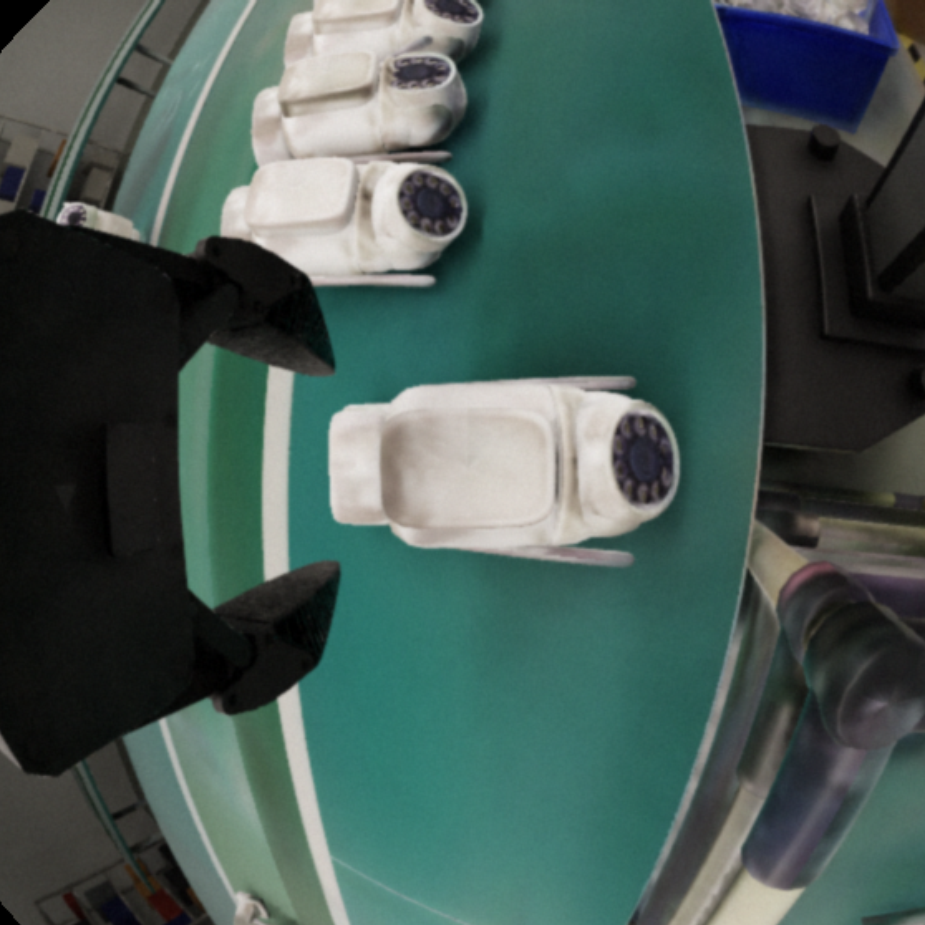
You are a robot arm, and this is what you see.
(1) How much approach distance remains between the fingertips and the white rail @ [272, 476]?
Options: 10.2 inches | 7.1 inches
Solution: 7.1 inches
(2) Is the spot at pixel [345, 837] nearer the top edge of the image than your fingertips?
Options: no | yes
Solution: no
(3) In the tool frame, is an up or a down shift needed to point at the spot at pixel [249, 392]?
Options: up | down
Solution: up
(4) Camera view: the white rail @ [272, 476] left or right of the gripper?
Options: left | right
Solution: left
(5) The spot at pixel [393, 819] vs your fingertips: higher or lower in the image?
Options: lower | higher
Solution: lower
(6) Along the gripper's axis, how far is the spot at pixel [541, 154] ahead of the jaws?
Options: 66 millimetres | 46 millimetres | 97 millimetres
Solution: 97 millimetres
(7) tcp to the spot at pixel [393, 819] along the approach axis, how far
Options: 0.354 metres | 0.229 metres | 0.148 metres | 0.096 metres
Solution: 0.148 metres
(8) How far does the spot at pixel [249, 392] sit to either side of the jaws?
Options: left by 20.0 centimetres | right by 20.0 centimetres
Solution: left by 20.0 centimetres
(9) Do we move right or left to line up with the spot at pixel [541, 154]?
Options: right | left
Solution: right
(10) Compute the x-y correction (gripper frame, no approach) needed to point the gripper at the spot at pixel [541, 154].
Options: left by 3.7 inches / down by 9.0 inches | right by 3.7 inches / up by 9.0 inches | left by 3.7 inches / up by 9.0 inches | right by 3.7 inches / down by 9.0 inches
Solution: right by 3.7 inches / up by 9.0 inches
